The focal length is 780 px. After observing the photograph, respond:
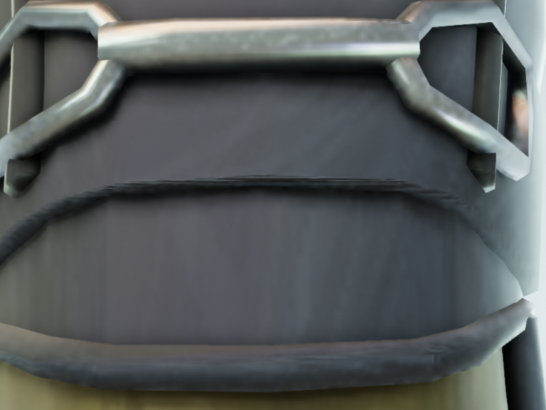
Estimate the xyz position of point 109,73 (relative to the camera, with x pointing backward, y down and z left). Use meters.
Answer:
(-0.060, -0.010, 0.013)

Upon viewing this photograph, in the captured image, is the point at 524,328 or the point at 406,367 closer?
the point at 406,367

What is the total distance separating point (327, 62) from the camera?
0.201 feet

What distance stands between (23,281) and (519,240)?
0.046 meters

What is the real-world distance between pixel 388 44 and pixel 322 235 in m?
0.017

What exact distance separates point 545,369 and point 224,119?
0.352 feet

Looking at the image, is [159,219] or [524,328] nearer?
[159,219]

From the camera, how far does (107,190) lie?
5.7 centimetres

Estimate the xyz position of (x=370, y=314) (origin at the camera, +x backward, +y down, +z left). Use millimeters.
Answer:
(-52, 7, -6)

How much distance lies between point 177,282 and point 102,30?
0.070 feet

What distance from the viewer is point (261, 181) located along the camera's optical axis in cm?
5.7

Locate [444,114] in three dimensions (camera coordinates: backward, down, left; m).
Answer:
(-0.061, -0.007, -0.013)

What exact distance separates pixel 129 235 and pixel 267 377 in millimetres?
15

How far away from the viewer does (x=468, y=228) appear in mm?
66

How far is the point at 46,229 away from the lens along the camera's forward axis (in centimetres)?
6.2

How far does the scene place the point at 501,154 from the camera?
6.6cm

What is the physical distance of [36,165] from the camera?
0.062m

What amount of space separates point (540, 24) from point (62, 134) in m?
0.068

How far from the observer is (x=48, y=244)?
61 mm

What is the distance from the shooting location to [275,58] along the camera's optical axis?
61 millimetres
